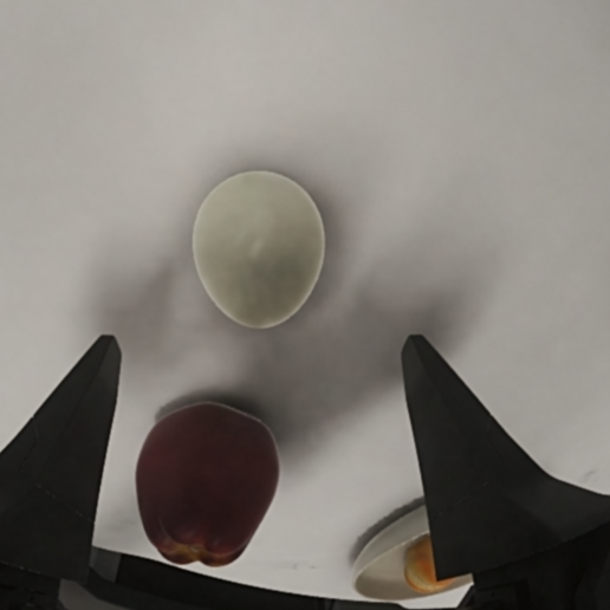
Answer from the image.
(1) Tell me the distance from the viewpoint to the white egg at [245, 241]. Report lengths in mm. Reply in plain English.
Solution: About 118 millimeters.
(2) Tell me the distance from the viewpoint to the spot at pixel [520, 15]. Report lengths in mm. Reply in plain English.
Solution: About 127 millimeters.
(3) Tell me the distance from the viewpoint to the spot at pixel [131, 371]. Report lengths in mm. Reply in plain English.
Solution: About 196 millimeters.
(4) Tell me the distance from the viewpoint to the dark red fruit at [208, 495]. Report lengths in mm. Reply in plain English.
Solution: About 156 millimeters.
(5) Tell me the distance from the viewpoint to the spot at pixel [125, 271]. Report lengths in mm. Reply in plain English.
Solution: About 167 millimeters.
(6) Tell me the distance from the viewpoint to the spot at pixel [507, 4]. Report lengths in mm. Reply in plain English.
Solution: About 124 millimeters.
